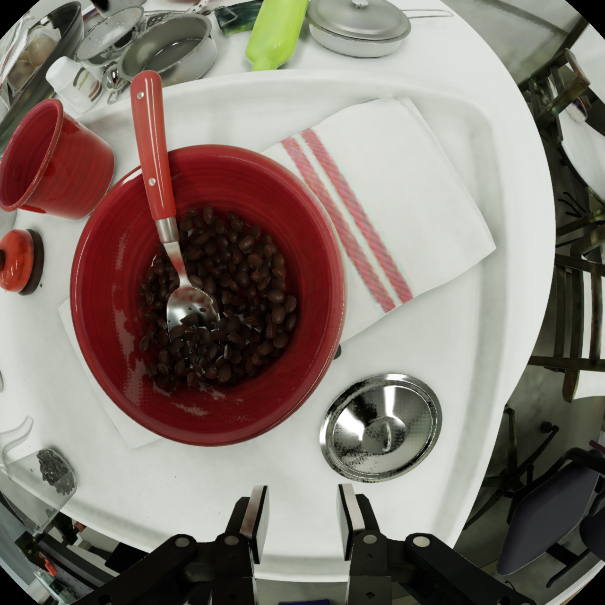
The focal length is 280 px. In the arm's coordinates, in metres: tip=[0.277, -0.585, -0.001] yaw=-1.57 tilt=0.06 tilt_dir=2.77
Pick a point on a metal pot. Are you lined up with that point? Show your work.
Metal pot: at (169, 38)
Where the gripper would land: (304, 430)
Offset right in the image ~ -0.139 m
Offset up in the image ~ 0.371 m
Image right, in the arm's axes = (cos(yaw), sin(yaw)) = (cos(-1.57), sin(-1.57)) = (0.001, -1.000)
Image up, in the arm's axes = (-sin(yaw), cos(yaw)) = (1.000, 0.001)
Move = offset right * image right + offset up * image up = -0.139 * (0.001, -1.000) + 0.371 * (1.000, 0.001) = (0.371, 0.139) m
New position = tip + move = (0.277, -0.585) + (0.371, 0.139) = (0.648, -0.446) m
Distance to move = sqrt(0.371**2 + 0.139**2) = 0.396 m
Lined up (within 0.02 m)? 0.396 >= 0.02, so no
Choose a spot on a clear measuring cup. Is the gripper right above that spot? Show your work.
Clear measuring cup: at (40, 471)
Where the gripper would land: (304, 430)
Offset right in the image ~ -0.272 m
Offset up in the image ~ -0.077 m
Image right, in the arm's axes = (cos(yaw), sin(yaw)) = (cos(-1.57), sin(-1.57)) = (0.001, -1.000)
Image up, in the arm's axes = (-sin(yaw), cos(yaw)) = (1.000, 0.001)
Move = offset right * image right + offset up * image up = -0.272 * (0.001, -1.000) + (-0.077) * (1.000, 0.001) = (-0.077, 0.272) m
New position = tip + move = (0.277, -0.585) + (-0.077, 0.272) = (0.200, -0.313) m
Distance to move = sqrt((-0.077)**2 + 0.272**2) = 0.283 m
Lined up (within 0.02 m)? 0.283 >= 0.02, so no
